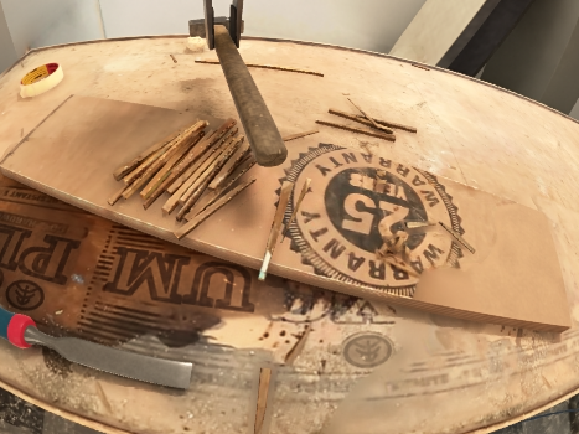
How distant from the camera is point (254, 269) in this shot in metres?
0.24

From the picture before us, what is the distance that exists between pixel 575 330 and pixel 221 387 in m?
0.39

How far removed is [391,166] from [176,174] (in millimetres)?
218

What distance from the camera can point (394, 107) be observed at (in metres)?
0.43

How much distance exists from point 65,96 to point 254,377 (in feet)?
1.58

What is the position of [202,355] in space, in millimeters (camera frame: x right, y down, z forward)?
(-59, 100, 197)

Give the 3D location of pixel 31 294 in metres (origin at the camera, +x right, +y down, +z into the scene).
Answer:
(-0.219, 0.073, 0.192)

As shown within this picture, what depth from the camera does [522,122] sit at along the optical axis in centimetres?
50.0

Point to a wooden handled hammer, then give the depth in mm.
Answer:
[264,140], 220 mm

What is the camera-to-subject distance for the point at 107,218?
0.823 ft

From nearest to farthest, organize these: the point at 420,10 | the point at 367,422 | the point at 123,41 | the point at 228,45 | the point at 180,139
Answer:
the point at 367,422 → the point at 180,139 → the point at 228,45 → the point at 123,41 → the point at 420,10

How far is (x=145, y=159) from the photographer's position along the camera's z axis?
10.72 inches

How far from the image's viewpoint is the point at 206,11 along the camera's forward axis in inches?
11.08

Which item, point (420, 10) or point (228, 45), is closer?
point (228, 45)

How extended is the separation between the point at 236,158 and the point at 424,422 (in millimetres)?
279

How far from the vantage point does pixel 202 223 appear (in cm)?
24.2

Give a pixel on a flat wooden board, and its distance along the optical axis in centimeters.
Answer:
(72, 160), 26.4 centimeters

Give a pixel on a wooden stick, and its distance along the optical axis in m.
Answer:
[158,179], 0.255 m

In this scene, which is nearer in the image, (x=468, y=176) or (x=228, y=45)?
(x=228, y=45)

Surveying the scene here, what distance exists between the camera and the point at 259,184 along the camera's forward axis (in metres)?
0.28
